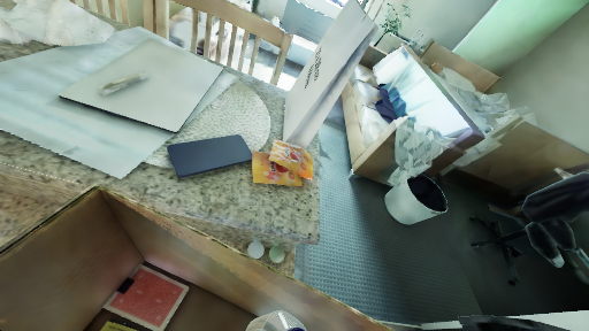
the flat gray laptop seen at (168, 78) distance from viewpoint = 487 millimetres.
the white paper bag seen at (300, 131) distance from viewpoint = 503 millimetres.
the round woven placemat seen at (238, 101) distance from viewpoint = 552 millimetres.
the round white container seen at (421, 205) distance from viewpoint = 1625 millimetres.
the spot at pixel (73, 61) distance from viewpoint = 427 millimetres.
the dark mobile phone seen at (185, 153) distance from viewpoint = 385 millimetres.
distance camera to the wooden seat seen at (260, 30) = 769 millimetres.
